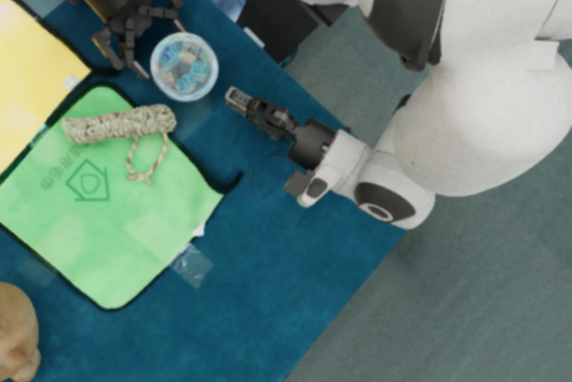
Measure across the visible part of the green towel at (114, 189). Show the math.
True size ≈ 31.8 cm
Opposite edges: (22, 158), (209, 221)
Size in the image = √((209 - 22)² + (221 - 158)²) = 197 px
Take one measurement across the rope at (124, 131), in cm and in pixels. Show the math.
True size ≈ 13.5 cm
Opposite edges: (87, 116), (166, 150)
Size in the image = √((166 - 87)² + (150 - 116)²) = 86 px
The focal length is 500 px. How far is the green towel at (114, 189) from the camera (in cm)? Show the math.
Depth = focal length × true size / size in the image = 500 × 31.8 / 197 = 80.7 cm
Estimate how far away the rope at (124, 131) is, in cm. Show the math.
Depth = focal length × true size / size in the image = 500 × 13.5 / 86 = 78.5 cm
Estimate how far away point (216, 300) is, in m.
0.873
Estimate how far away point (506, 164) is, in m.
0.353
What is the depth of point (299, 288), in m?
0.900
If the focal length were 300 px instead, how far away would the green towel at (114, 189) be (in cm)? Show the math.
Depth = focal length × true size / size in the image = 300 × 31.8 / 197 = 48.4 cm
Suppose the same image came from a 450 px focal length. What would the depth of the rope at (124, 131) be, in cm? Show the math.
Depth = focal length × true size / size in the image = 450 × 13.5 / 86 = 70.6 cm
